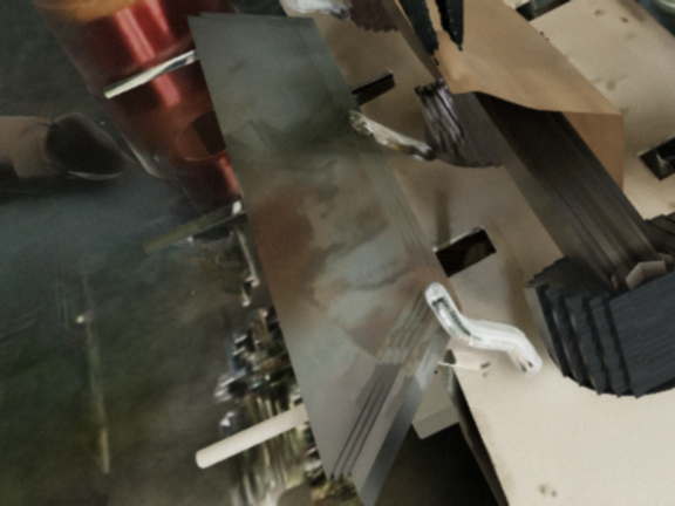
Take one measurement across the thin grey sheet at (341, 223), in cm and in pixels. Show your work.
True size ≈ 7.6 cm
Opposite edges: (256, 249), (391, 208)
Apparent size = √((391 - 256)² + (249 - 208)²) = 141 px
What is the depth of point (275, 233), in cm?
56.0
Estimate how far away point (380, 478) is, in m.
0.445
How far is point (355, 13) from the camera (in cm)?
76.6
